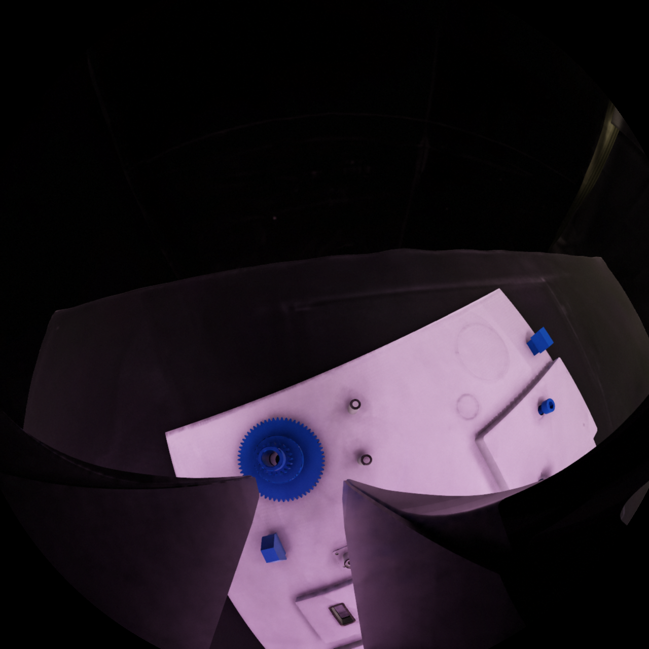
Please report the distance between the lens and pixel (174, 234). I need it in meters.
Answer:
0.562 m
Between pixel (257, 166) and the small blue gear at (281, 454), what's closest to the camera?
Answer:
the small blue gear at (281, 454)
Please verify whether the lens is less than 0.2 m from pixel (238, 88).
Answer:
no
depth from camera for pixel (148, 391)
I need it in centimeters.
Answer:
19.2 cm
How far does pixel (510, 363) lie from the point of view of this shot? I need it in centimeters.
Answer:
20.2 cm
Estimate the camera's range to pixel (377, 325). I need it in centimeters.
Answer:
23.3 cm
